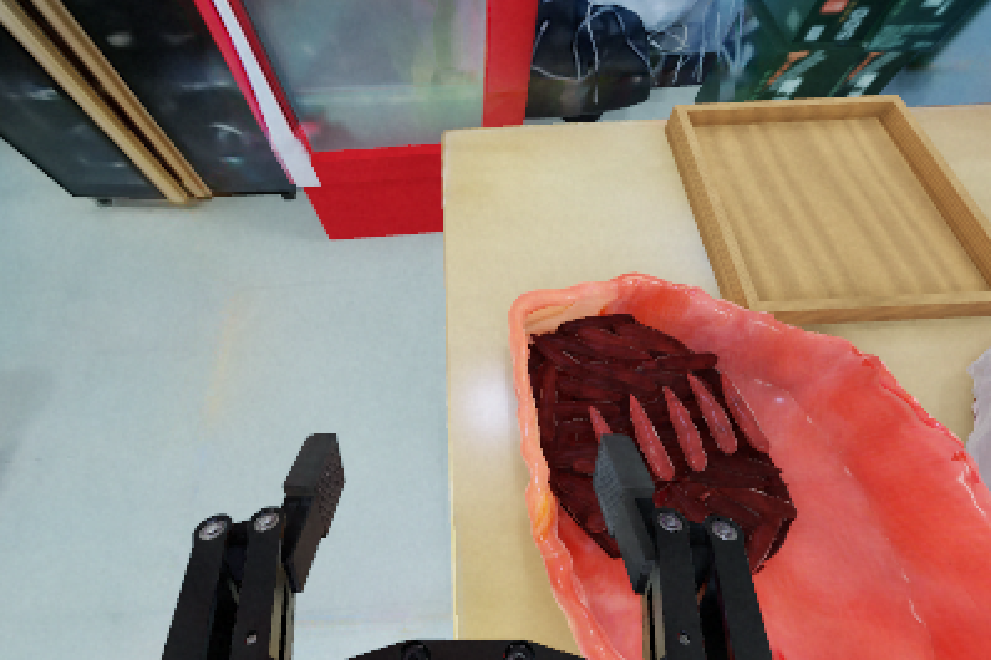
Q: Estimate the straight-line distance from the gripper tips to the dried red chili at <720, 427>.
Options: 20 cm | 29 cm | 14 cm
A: 20 cm
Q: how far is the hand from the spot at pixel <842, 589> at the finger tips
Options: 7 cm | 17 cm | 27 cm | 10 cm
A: 27 cm
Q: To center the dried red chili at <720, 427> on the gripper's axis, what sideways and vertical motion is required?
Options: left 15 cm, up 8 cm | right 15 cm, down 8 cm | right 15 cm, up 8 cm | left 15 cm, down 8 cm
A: right 15 cm, down 8 cm
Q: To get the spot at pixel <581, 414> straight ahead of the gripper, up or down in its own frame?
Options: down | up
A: down
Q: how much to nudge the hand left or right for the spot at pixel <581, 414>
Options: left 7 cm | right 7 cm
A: right 7 cm
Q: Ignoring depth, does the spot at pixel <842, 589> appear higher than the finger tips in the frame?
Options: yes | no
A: no
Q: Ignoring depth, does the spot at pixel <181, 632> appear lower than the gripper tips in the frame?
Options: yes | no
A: yes
